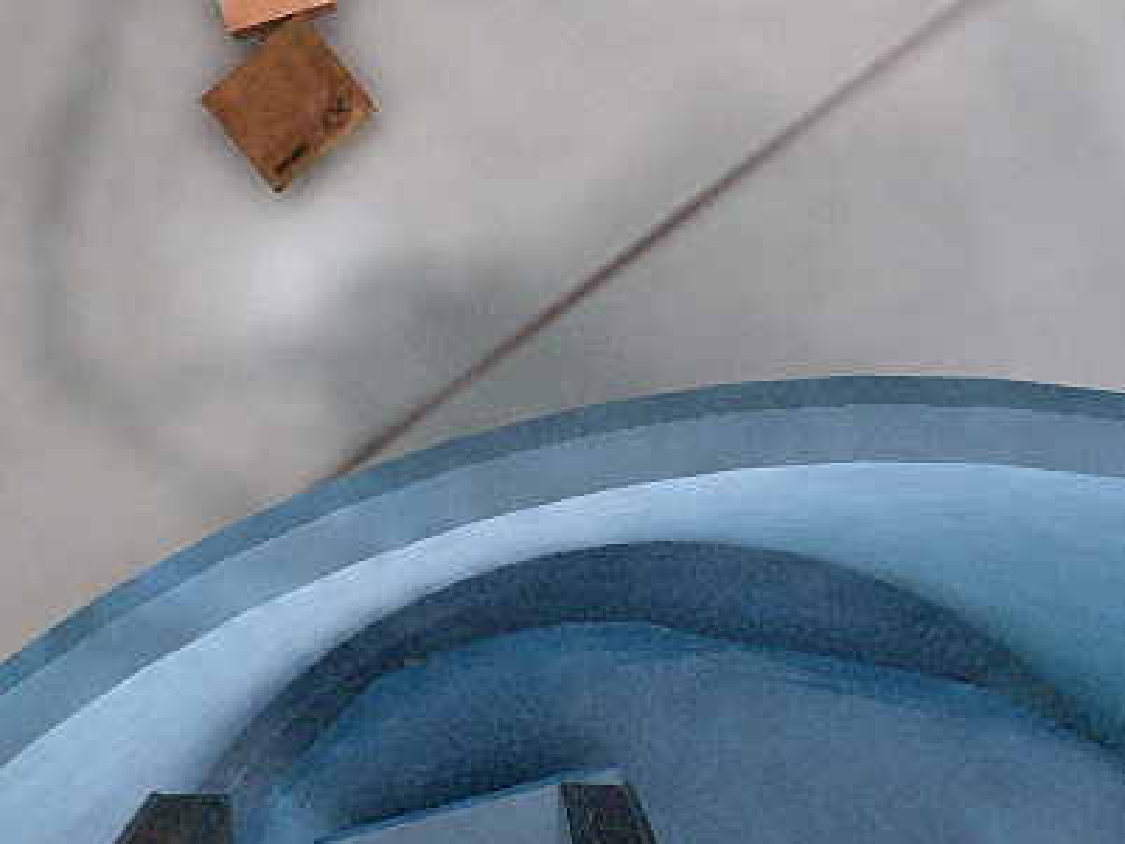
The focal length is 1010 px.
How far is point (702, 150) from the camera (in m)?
0.220
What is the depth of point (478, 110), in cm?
21.9
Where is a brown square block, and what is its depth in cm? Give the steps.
Position in the image: (298, 121)
Edge pixels: (238, 146), (339, 59)
Size in the image = sqrt((339 - 238)^2 + (146 - 59)^2) = 133 px
Real size ≈ 2.8 cm
Depth = focal length * real size / size in the image = 1010 * 2.8 / 133 = 21.3 cm
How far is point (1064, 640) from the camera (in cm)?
20.0
